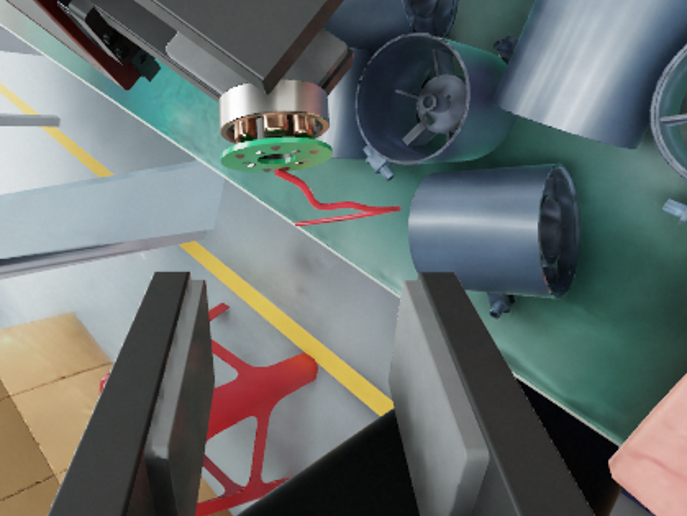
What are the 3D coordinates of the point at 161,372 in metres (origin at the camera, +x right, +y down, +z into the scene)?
(-0.026, 0.016, 0.070)

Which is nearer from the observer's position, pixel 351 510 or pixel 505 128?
pixel 505 128

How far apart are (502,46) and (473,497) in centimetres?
19.7

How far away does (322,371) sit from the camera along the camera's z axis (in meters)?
1.30

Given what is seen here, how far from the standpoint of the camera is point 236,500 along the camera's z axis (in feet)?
4.16

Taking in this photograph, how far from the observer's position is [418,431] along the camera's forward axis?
86 millimetres

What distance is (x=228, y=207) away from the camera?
56.07 inches

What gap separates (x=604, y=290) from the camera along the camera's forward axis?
0.763 feet

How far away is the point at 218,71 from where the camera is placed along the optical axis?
11.5 centimetres

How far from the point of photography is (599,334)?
0.24 metres

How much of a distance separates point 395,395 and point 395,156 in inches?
5.76

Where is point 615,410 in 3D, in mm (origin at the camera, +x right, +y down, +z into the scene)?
(115, 64, 239)

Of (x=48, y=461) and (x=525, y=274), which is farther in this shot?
(x=48, y=461)

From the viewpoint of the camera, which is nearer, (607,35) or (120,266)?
(607,35)

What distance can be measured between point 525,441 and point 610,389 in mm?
197

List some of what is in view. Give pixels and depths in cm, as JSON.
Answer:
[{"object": "red stool", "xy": [248, 398], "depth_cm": 117.9}]

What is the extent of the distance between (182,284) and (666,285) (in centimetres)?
20.3

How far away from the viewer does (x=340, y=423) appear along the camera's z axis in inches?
51.04
